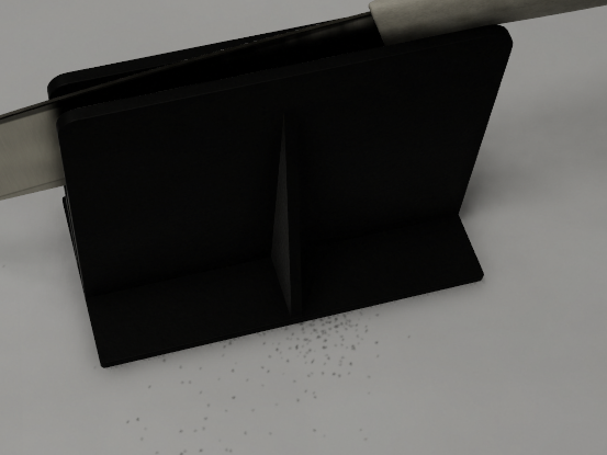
Quick one: the surface at <537, 52> or the surface at <406, 67>, which is farther out from the camera?
Answer:
the surface at <537, 52>
What's the 3D distance the black knife stand seen at <363, 208> to the surface at <516, 179>, in centimeters?
Answer:
8.2 cm
The surface at <470, 95> to the surface at <537, 52>, how far, in centimeters?
Answer:
14.2 cm
How far is the surface at <38, 383> located from the surface at <177, 315>, in centimeters?
Answer:
6.0 cm
